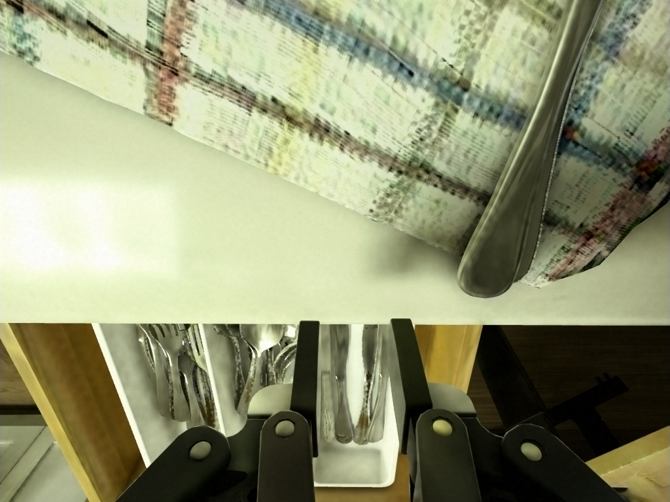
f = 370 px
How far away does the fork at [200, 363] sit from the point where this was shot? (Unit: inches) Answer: 15.1in.
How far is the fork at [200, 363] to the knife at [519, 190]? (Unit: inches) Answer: Best guess: 13.9in.
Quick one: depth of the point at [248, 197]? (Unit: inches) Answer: Somewhere near 5.8in.
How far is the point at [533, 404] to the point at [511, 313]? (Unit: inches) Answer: Somewhere around 26.1in.
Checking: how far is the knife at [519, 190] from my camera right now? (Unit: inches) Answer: The knife at [519, 190] sits about 5.3in away.
